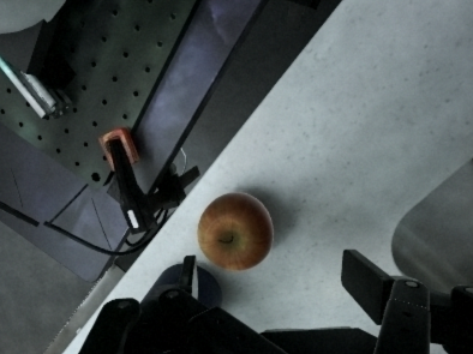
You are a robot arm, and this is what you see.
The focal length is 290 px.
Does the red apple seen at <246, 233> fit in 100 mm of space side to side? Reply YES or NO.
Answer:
YES
